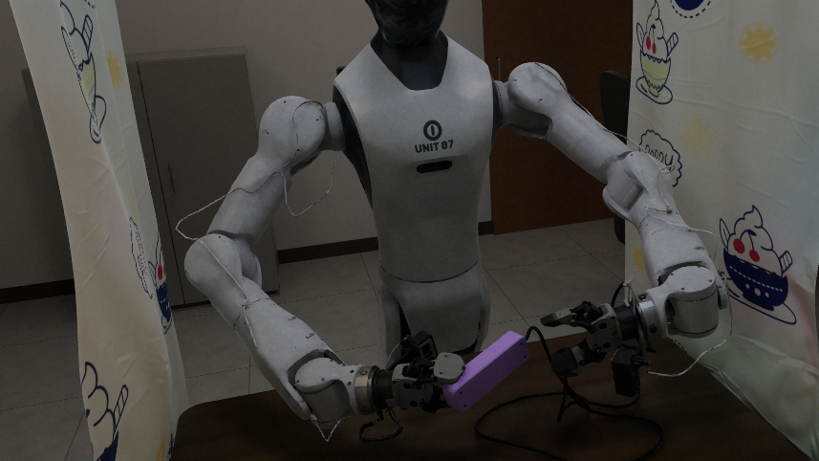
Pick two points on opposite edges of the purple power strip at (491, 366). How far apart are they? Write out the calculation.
Actual span ≈ 16.5 cm
Edges: (447, 403), (525, 338)
Apparent span = sqrt((525 - 447)^2 + (403 - 338)^2) = 102 px
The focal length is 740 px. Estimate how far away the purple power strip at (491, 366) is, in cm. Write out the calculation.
Depth = focal length * actual span / apparent span = 740 * 16.5 / 102 = 119.7 cm
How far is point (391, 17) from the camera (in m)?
1.297
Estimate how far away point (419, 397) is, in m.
1.183
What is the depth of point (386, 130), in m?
1.351
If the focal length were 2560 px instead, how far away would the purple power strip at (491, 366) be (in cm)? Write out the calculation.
Depth = focal length * actual span / apparent span = 2560 * 16.5 / 102 = 414.1 cm
